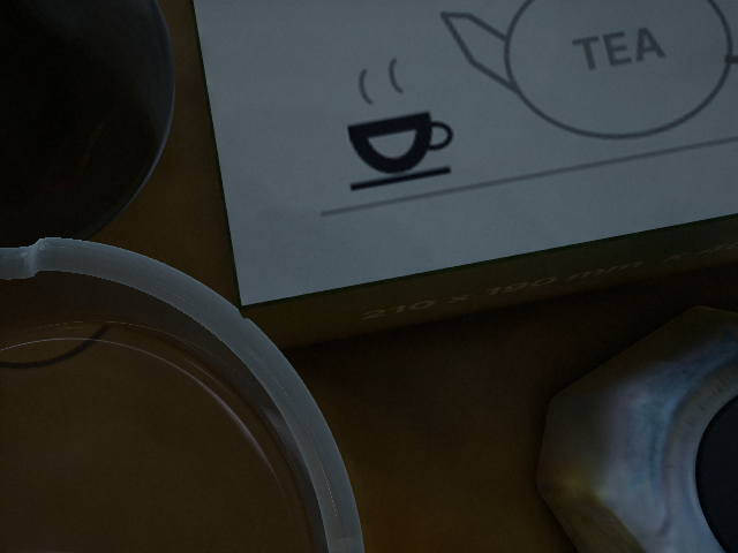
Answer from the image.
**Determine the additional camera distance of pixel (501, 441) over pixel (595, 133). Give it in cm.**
3.6cm

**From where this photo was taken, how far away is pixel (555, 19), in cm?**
13.5cm

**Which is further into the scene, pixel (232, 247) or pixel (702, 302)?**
Pixel (702, 302)

